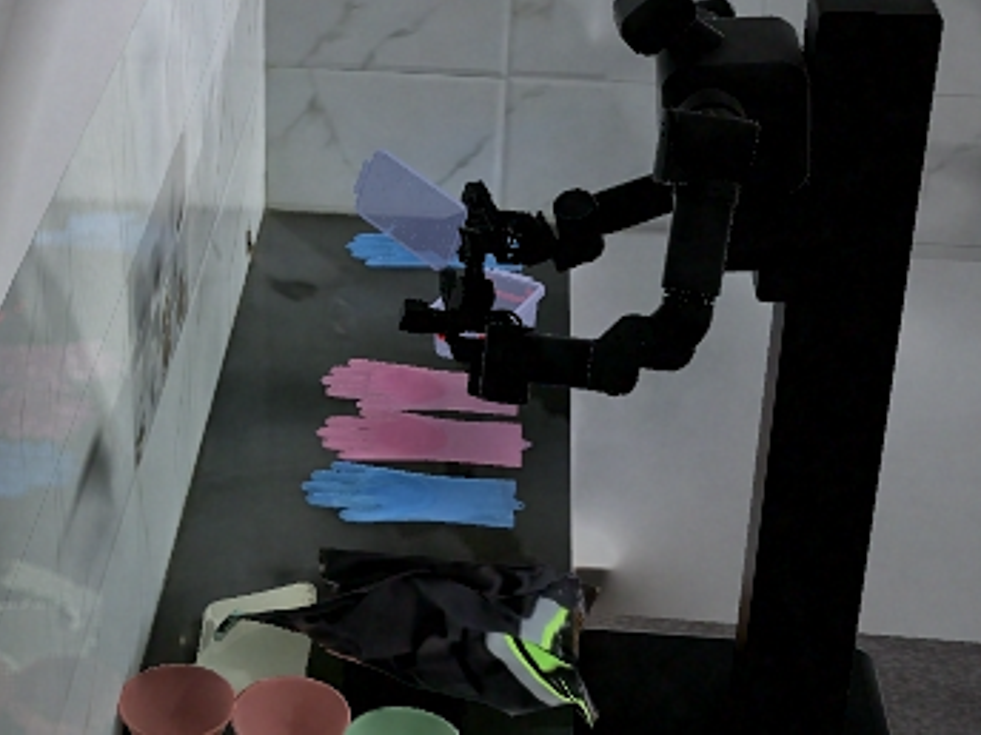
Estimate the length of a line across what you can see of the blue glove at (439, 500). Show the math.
True size ≈ 32.9 cm
Edges: (300, 486), (514, 509)
Size in pixels = √((514 − 300)² + (509 − 486)²) = 215 px
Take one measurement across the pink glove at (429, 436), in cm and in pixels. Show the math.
True size ≈ 33.1 cm
Edges: (317, 432), (524, 440)
Size in pixels = √((524 − 317)² + (440 − 432)²) = 207 px
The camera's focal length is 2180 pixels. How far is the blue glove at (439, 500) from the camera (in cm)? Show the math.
Depth = focal length × true size ÷ size in pixels = 2180 × 32.9 ÷ 215 = 333.6 cm
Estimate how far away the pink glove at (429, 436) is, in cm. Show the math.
Depth = focal length × true size ÷ size in pixels = 2180 × 33.1 ÷ 207 = 348.6 cm
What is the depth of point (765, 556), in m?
3.629
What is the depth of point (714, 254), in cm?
312.1
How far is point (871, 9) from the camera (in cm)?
322.9
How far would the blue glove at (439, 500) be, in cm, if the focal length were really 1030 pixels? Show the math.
Depth = focal length × true size ÷ size in pixels = 1030 × 32.9 ÷ 215 = 157.6 cm
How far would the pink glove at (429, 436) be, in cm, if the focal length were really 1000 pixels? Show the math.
Depth = focal length × true size ÷ size in pixels = 1000 × 33.1 ÷ 207 = 159.9 cm
